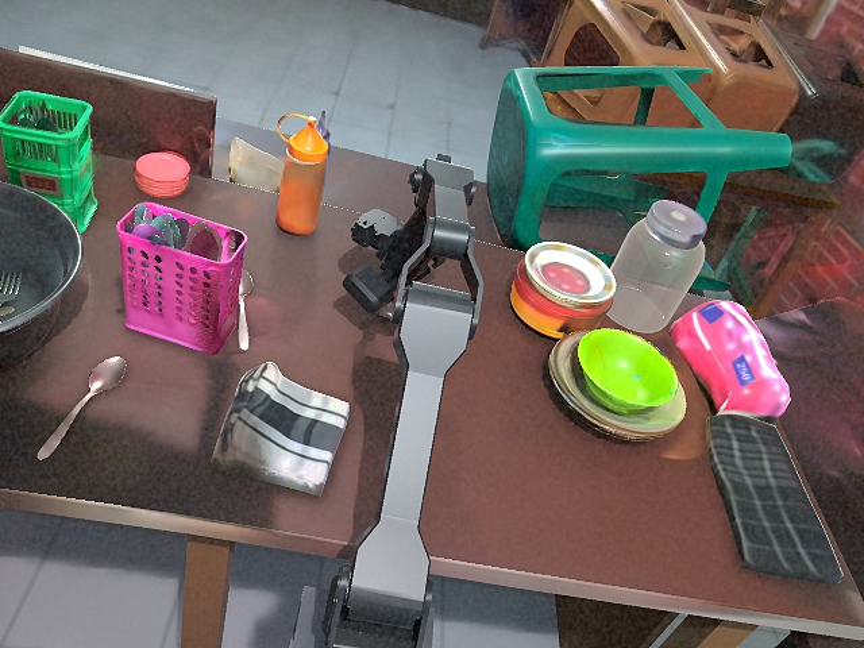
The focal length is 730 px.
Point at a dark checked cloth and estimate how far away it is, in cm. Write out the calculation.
Location: (775, 497)
Opposite edges: (725, 414), (794, 579)
Apparent size = √((794 - 725)² + (579 - 414)²) = 179 px
True size ≈ 24.9 cm
Depth = focal length × true size / apparent size = 730 × 24.9 / 179 = 101.5 cm
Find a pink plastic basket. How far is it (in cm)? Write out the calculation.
Location: (176, 313)
Opposite edges: (156, 337), (195, 216)
Apparent size = √((195 - 156)² + (337 - 216)²) = 127 px
True size ≈ 17.1 cm
Depth = focal length × true size / apparent size = 730 × 17.1 / 127 = 98.3 cm
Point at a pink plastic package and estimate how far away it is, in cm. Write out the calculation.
Location: (716, 347)
Opposite edges: (700, 305), (761, 420)
Apparent size = √((761 - 700)² + (420 - 305)²) = 130 px
True size ≈ 21.2 cm
Depth = focal length × true size / apparent size = 730 × 21.2 / 130 = 119.0 cm
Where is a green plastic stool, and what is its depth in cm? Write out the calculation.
Location: (533, 164)
Opposite edges: (487, 165), (735, 128)
Apparent size = √((735 - 487)² + (165 - 128)²) = 251 px
True size ≈ 46.7 cm
Depth = focal length × true size / apparent size = 730 × 46.7 / 251 = 135.8 cm
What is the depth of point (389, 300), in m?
1.001
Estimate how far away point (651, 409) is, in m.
1.062
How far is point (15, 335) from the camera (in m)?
0.830
